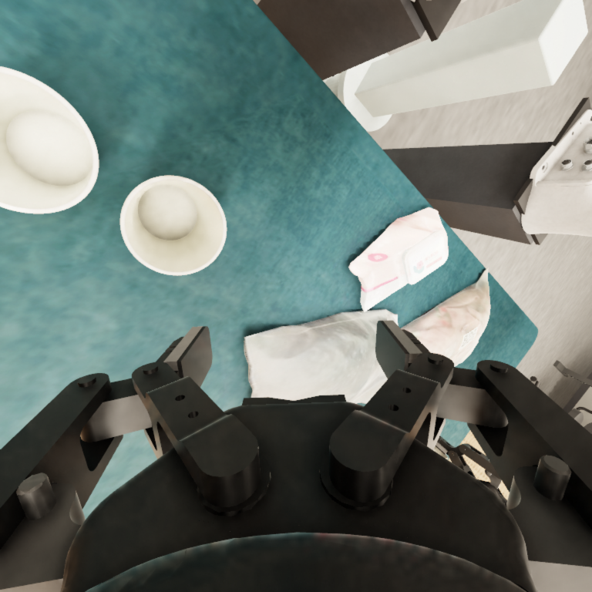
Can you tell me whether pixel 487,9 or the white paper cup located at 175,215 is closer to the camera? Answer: white paper cup located at 175,215
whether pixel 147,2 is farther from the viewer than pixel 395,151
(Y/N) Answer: N.
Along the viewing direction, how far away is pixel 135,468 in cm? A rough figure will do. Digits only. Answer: 38
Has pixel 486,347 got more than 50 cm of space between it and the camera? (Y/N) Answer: Y.
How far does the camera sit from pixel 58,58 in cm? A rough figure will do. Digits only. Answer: 21
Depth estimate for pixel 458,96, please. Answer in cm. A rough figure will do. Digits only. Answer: 52
